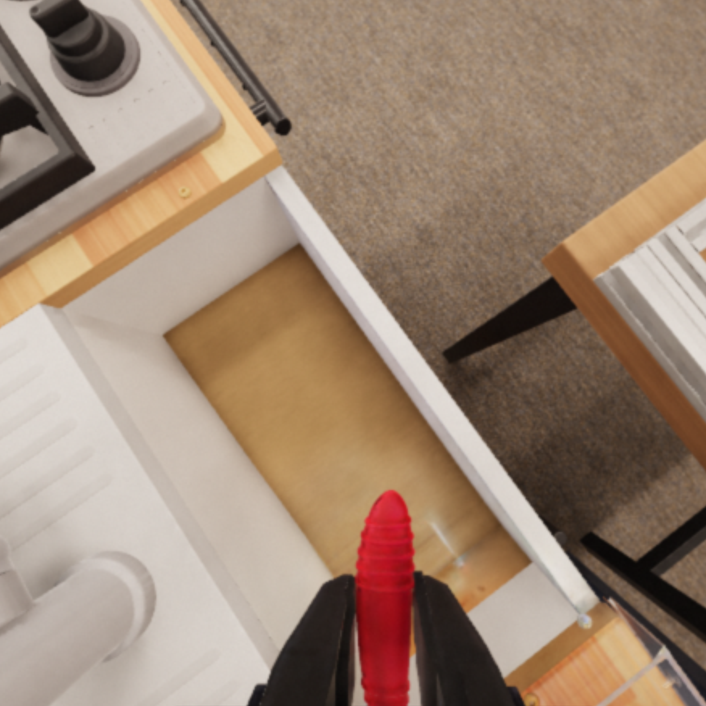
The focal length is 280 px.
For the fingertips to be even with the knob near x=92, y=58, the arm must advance 0.023 m.
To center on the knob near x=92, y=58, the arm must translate left.
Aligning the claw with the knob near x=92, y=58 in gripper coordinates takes 0.153 m to the left and 0.254 m up.
